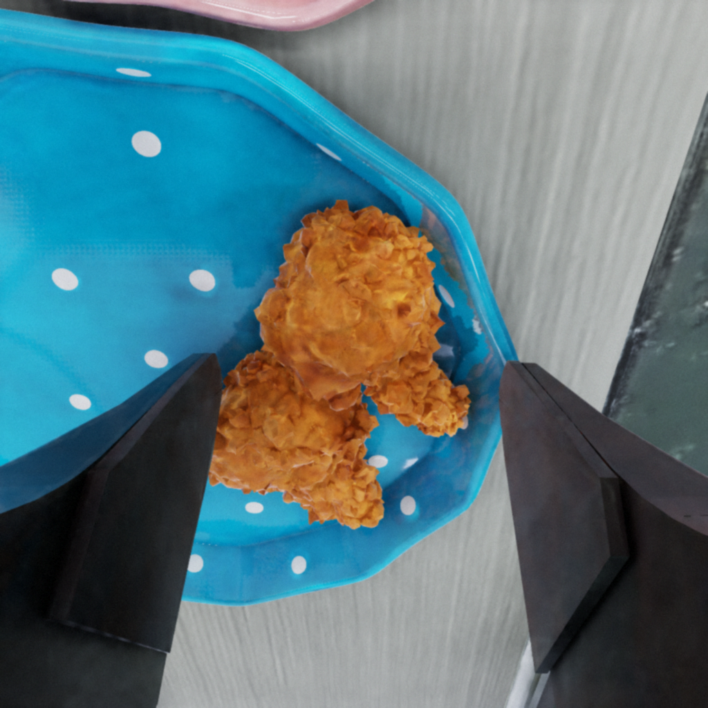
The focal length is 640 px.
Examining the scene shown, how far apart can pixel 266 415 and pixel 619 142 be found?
10.8 centimetres

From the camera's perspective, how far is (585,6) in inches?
5.21

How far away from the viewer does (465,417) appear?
183 mm

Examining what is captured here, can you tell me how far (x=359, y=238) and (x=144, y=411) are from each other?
5.7 cm

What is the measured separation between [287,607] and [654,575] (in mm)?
234

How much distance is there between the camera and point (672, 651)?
73 millimetres

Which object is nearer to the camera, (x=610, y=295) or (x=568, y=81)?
(x=568, y=81)

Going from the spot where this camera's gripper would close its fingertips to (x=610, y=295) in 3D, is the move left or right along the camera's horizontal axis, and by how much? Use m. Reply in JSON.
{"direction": "right", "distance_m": 0.068}

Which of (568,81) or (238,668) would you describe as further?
(238,668)

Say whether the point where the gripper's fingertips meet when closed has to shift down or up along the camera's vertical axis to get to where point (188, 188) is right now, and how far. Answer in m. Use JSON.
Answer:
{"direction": "up", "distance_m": 0.040}

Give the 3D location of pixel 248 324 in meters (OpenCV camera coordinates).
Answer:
(-0.029, -0.008, 0.178)

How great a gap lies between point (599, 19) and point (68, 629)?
14.8cm

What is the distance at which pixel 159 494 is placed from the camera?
114 mm

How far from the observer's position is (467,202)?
160mm

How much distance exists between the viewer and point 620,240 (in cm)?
16.6

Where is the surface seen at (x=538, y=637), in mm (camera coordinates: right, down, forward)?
(35, 53, 120)

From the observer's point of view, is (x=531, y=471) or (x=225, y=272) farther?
(x=225, y=272)

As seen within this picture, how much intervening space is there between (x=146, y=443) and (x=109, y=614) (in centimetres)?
2.6

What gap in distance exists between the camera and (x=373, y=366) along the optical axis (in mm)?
143

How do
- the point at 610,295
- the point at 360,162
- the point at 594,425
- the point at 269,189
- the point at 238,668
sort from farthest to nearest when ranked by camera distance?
the point at 238,668 → the point at 610,295 → the point at 269,189 → the point at 360,162 → the point at 594,425

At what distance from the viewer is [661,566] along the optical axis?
0.248 feet

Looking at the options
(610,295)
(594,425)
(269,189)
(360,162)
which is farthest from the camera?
(610,295)

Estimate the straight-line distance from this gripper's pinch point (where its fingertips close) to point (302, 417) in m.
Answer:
0.031

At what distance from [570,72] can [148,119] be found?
0.094 meters

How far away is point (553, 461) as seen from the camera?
10.9cm

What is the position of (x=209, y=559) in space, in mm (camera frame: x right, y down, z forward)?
(-55, 77, 240)

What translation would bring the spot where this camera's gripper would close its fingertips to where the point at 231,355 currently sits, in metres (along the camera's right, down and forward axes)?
(-0.038, 0.000, 0.040)
